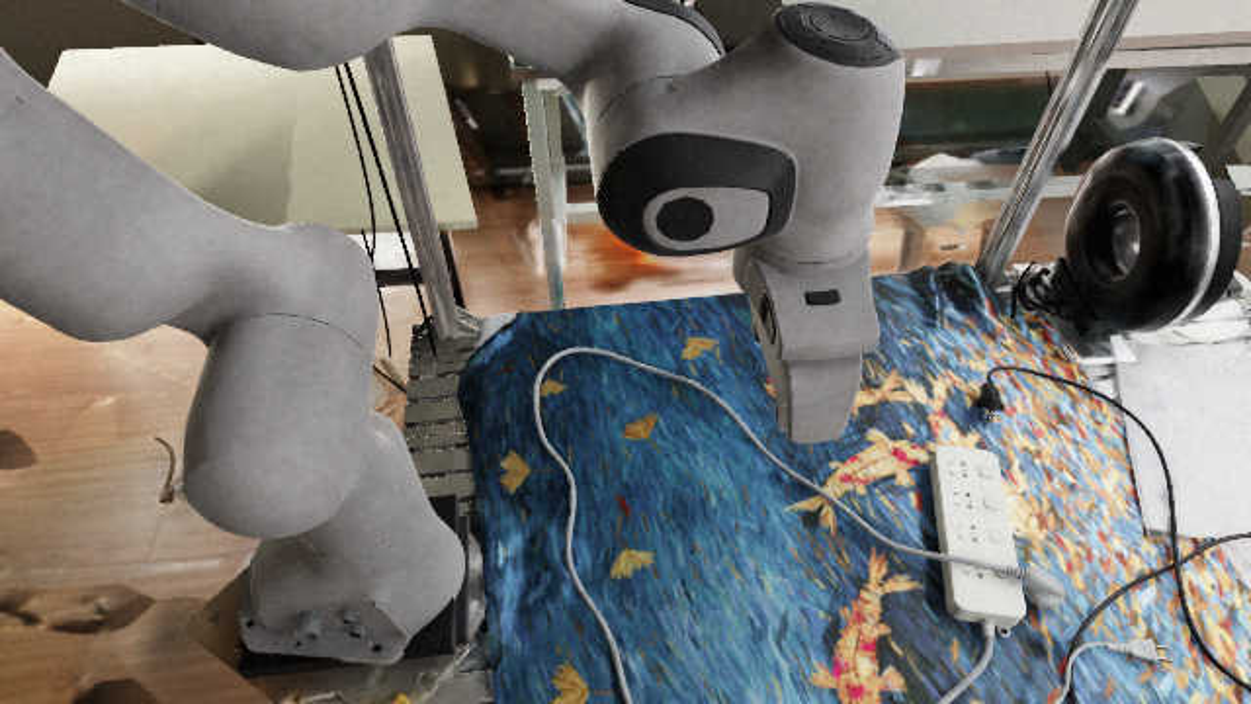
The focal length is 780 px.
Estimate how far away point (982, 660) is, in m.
0.785
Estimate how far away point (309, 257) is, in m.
0.548
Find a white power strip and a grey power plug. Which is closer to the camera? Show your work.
White power strip: at (962, 472), depth: about 91.3 cm
Grey power plug: at (1038, 587), depth: about 80.6 cm
Comparison: 80.6 < 91.3
Closer to the camera: grey power plug
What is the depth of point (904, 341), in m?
1.089
